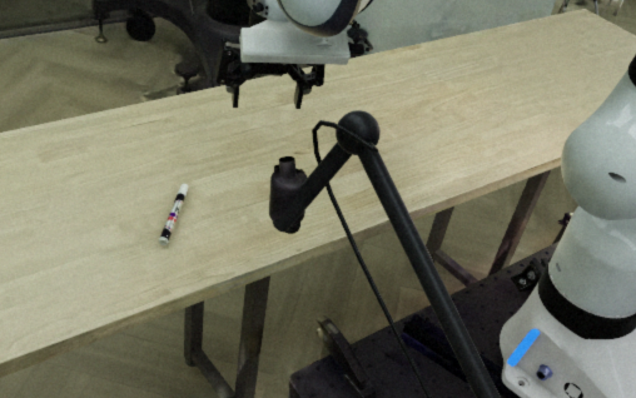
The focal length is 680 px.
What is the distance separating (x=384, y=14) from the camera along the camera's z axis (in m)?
2.577

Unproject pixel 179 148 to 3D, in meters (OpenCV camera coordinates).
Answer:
(-0.263, -0.096, 1.291)

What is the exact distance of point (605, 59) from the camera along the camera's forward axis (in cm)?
183.5

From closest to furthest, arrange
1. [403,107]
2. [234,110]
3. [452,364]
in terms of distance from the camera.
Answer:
[452,364] → [234,110] → [403,107]

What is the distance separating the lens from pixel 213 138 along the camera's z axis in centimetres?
133.0

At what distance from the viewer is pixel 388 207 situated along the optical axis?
0.615 metres

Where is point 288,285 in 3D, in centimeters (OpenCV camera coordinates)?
(-8.6, 25.5, 199.3)

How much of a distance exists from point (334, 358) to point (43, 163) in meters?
0.669

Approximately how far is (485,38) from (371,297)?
31.47 inches

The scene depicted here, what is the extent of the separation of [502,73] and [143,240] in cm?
102.9

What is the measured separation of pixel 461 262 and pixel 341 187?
1017 millimetres

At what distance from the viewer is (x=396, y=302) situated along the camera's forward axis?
6.562 ft

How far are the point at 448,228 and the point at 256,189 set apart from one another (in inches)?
47.18

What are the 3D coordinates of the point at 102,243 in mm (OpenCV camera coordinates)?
(-342, 70, 1078)

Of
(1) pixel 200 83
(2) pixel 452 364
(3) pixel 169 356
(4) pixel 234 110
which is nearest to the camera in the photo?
(2) pixel 452 364

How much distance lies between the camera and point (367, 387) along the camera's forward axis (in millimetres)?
840

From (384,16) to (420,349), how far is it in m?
1.913

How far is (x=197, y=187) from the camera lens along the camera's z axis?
1.212 meters

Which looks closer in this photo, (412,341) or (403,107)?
(412,341)

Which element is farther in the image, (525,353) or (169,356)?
(169,356)

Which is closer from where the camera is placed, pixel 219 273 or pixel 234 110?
pixel 219 273

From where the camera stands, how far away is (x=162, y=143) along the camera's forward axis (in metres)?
1.296

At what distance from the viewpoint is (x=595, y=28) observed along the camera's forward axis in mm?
1988
